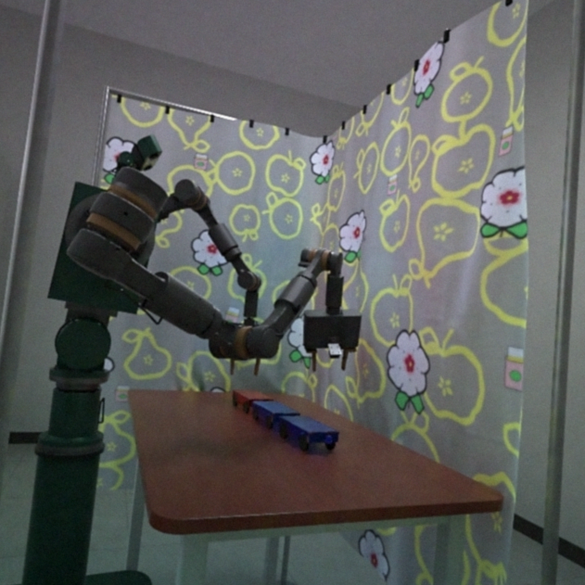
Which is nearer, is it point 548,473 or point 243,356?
point 548,473

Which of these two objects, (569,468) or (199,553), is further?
(569,468)

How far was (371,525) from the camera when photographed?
0.769 metres

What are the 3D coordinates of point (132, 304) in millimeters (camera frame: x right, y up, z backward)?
(-335, -25, -977)

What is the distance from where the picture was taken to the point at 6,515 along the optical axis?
2.149 m

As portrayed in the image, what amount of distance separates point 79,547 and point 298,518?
0.646 metres

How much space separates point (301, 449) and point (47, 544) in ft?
1.886

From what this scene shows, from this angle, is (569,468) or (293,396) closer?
(293,396)

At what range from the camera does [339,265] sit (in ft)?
3.696

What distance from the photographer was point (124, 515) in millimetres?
2273

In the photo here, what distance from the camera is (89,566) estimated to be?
1798 millimetres

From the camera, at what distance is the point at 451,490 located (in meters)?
0.814

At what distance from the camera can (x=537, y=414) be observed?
250.9 cm

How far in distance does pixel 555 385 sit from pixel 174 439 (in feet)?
2.378

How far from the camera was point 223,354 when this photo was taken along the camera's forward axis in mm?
971

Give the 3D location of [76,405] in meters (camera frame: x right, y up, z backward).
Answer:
(-0.474, -0.248, -1.027)

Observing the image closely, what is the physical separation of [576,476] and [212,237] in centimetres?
210.7

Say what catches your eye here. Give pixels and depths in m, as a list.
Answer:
- blue carriage [297,426]: 1.007 m
- red carriage [237,395]: 1.376 m
